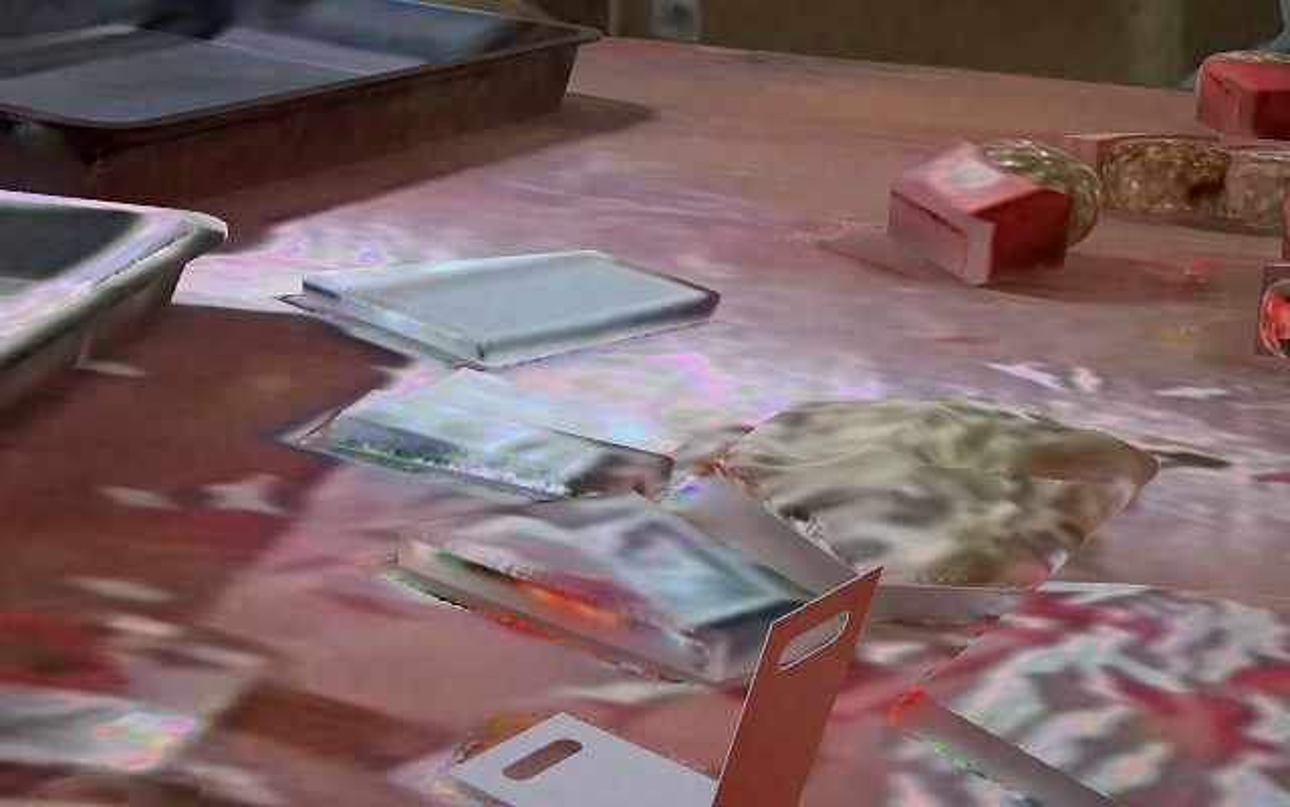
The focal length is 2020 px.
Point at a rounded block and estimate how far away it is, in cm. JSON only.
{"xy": [1143, 162], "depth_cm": 102.5}
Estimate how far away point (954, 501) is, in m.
0.58
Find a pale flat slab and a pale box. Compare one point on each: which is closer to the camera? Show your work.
Pale flat slab: at (512, 452), depth ≈ 64.8 cm
Pale box: at (533, 299), depth ≈ 80.3 cm
Depths: 64.8 < 80.3
Closer: pale flat slab
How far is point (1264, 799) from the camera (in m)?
0.47
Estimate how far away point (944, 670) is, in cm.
51.8
